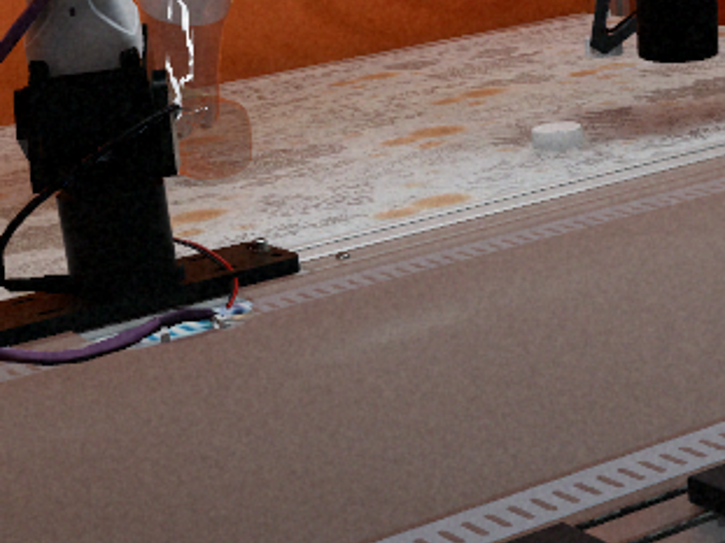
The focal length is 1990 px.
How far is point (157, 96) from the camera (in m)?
1.157
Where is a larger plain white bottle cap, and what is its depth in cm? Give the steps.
Location: (567, 131)
Opposite edges: (531, 139), (582, 132)
Apparent size = √((582 - 531)² + (139 - 132)²) = 51 px
Real size ≈ 3.9 cm
Distance = focal length × real size / apparent size = 1990 × 3.9 / 51 = 152.2 cm
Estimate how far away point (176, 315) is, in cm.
109.0
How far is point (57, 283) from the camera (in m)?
1.152
